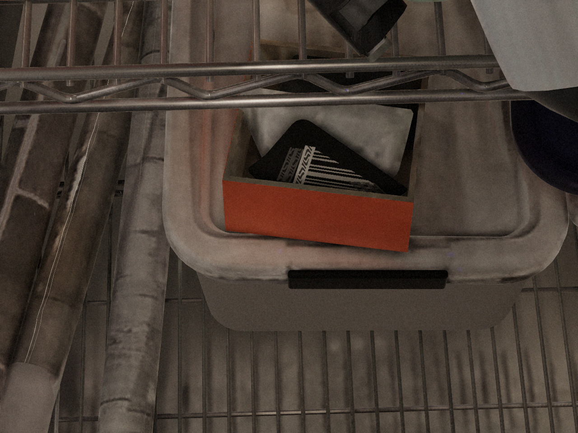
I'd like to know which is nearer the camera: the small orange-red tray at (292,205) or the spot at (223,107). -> The spot at (223,107).
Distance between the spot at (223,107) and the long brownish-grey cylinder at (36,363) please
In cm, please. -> 55.9 centimetres.
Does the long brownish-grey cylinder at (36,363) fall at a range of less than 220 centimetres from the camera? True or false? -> True.
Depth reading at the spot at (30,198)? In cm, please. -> 118.7 centimetres.
